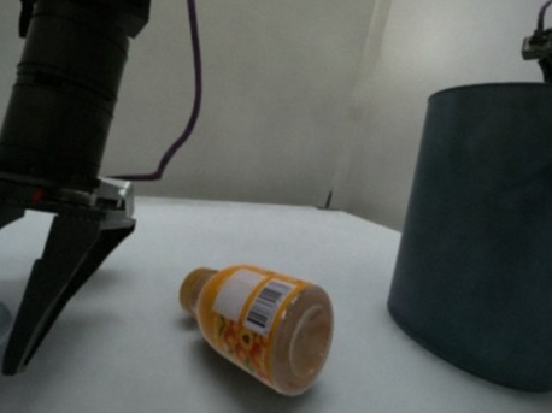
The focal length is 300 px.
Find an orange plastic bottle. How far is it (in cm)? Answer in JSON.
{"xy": [244, 330], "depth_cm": 18.1}
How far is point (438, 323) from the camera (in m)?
0.279
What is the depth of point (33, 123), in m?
0.174
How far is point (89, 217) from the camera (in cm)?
15.5
